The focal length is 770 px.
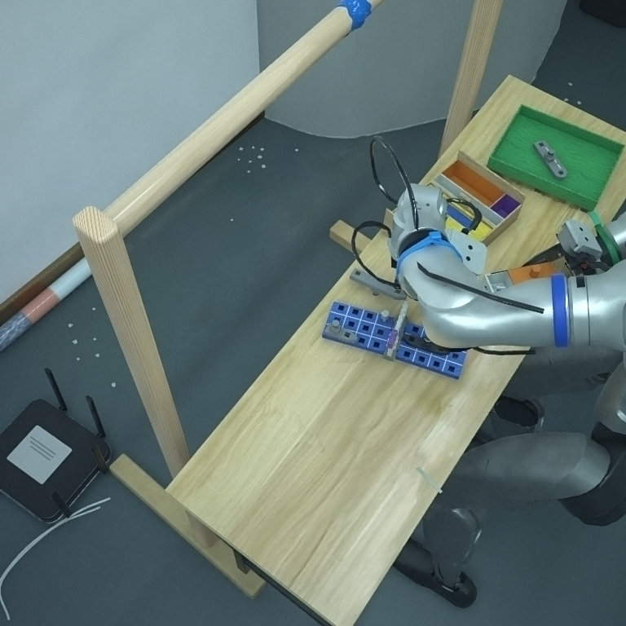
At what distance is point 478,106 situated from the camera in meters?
2.304

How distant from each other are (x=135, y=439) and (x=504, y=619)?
0.875 metres

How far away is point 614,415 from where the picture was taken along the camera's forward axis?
1.009 metres

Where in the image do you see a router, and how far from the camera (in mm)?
(40,478), 1656 mm

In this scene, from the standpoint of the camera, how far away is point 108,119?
1.763m

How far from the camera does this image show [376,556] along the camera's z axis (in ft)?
3.179

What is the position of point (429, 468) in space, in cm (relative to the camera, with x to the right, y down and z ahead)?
(15.5, 20.7, 103.0)

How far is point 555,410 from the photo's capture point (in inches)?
71.26

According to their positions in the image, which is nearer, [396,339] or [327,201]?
[396,339]

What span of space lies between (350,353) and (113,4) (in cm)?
94.7

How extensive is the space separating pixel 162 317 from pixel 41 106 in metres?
0.577

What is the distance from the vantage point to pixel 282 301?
6.392 feet

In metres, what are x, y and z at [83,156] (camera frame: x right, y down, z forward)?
(-0.525, -0.357, 1.768)

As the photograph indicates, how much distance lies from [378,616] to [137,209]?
3.758 feet

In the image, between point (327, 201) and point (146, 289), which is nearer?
point (146, 289)

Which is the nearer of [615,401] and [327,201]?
[615,401]

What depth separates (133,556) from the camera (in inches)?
63.57

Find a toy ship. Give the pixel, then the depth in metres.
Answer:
[542, 147], 1.301 metres

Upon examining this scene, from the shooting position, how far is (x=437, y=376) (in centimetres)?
110.1
